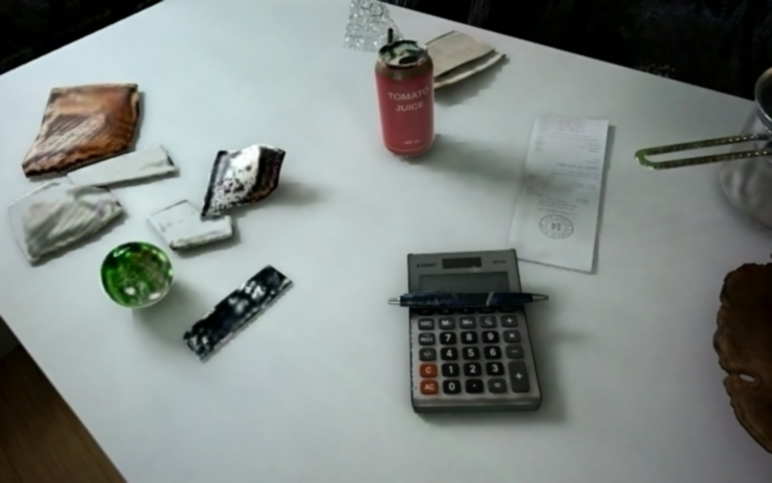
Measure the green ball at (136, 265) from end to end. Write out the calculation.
True span ~ 6.3 cm
Opposite edges: (136, 241), (136, 307)
Span in the image = 307 - 241 = 66 px
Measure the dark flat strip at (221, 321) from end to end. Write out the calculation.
True span ~ 10.9 cm
Opposite edges: (190, 348), (279, 272)
Span in the image = sqrt((279 - 190)**2 + (348 - 272)**2) = 117 px
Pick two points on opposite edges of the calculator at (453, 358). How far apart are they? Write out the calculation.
True span ~ 10.1 cm
Opposite edges: (410, 360), (534, 357)
Span in the image = sqrt((534 - 410)**2 + (360 - 357)**2) = 124 px
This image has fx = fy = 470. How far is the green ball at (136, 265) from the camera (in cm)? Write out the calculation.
Depth = focal length * true span / span in the image = 470 * 6.3 / 66 = 44.9 cm
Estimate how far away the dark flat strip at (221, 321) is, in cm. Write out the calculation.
Depth = focal length * true span / span in the image = 470 * 10.9 / 117 = 43.8 cm
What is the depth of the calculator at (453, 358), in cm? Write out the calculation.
Depth = focal length * true span / span in the image = 470 * 10.1 / 124 = 38.3 cm
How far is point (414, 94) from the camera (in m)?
0.511
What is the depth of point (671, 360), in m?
0.384
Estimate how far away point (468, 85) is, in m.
0.676
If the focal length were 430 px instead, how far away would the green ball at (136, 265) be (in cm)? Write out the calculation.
Depth = focal length * true span / span in the image = 430 * 6.3 / 66 = 41.0 cm
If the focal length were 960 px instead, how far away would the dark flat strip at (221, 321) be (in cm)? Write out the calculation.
Depth = focal length * true span / span in the image = 960 * 10.9 / 117 = 89.4 cm
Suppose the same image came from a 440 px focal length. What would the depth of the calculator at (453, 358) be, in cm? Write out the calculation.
Depth = focal length * true span / span in the image = 440 * 10.1 / 124 = 35.8 cm
